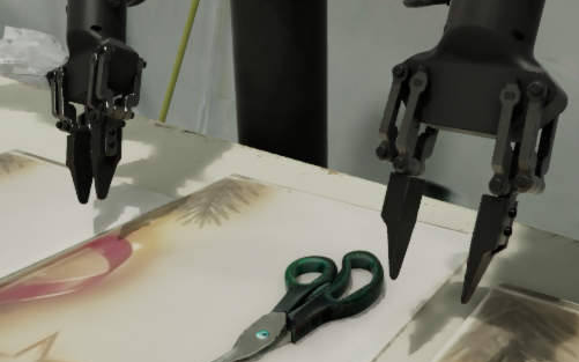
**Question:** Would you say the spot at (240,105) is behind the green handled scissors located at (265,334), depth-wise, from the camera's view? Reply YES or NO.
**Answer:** YES.

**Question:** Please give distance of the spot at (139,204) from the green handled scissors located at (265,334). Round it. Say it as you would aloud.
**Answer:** Twenty-seven centimetres.

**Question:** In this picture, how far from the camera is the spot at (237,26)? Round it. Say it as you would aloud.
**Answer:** Eighty-three centimetres.

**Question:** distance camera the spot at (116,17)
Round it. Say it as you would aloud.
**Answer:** Fifty-six centimetres.

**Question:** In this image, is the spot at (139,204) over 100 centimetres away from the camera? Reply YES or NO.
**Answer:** NO.

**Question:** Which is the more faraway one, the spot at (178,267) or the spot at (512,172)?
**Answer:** The spot at (178,267).

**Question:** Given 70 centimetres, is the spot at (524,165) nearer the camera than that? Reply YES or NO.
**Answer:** YES.

